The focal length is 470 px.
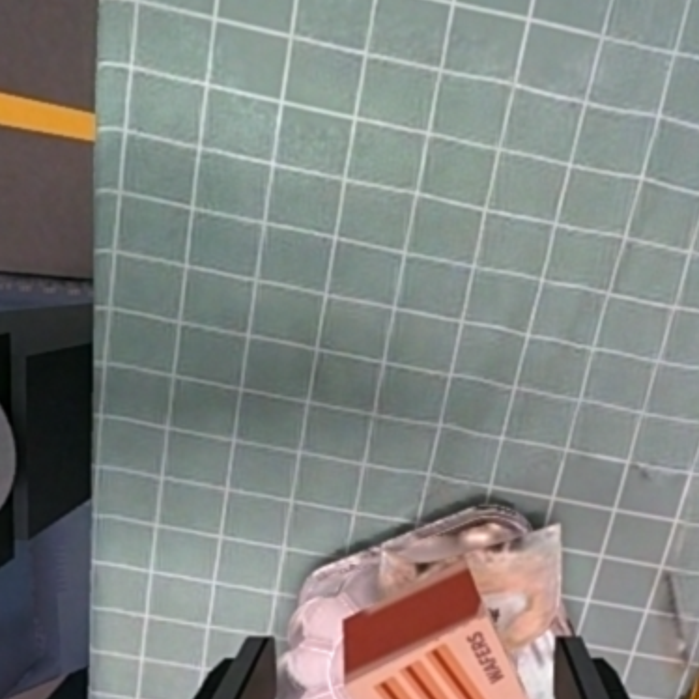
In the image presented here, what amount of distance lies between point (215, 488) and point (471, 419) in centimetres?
19.1

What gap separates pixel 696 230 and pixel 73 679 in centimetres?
88.8

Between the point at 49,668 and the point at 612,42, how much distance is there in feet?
2.672

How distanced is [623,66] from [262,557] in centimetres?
41.5

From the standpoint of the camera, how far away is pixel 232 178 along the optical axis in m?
0.320

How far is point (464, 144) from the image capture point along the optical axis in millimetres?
290

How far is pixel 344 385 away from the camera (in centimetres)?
33.0

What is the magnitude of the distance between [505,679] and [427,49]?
38.5 cm

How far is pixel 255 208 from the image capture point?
32.1cm

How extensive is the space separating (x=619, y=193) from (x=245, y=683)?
31.4 cm

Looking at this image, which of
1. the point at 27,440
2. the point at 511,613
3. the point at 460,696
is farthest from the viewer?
the point at 27,440

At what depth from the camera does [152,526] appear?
373 mm

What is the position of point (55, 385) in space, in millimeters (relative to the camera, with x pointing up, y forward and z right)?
(-29, 399, -210)

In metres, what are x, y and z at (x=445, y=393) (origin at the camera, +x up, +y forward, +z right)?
(-0.031, 0.318, 0.072)

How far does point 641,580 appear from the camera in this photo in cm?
31.3

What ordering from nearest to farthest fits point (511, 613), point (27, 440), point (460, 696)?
point (460, 696) < point (511, 613) < point (27, 440)

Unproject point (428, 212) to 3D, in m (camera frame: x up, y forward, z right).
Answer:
(0.089, 0.301, 0.057)

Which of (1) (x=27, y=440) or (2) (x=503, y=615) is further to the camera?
(1) (x=27, y=440)

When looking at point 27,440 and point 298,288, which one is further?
point 27,440

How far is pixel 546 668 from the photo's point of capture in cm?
33.6

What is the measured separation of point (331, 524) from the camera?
1.143 ft

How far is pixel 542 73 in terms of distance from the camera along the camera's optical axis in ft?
0.901
